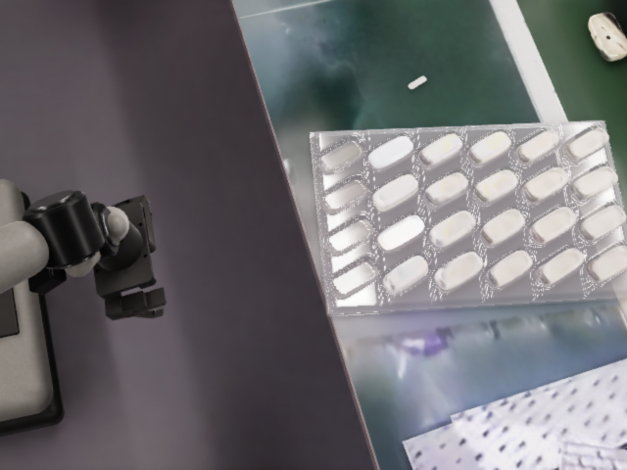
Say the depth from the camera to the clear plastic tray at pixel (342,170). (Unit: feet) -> Estimated at 5.1 feet.
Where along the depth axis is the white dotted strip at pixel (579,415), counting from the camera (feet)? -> 4.8 feet or so.
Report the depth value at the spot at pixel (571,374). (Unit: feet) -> 4.9 feet, roughly.
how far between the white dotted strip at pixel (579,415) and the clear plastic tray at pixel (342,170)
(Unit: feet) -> ~1.5 feet
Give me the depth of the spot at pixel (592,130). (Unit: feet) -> The camera is 5.3 feet from the spot at pixel (592,130).
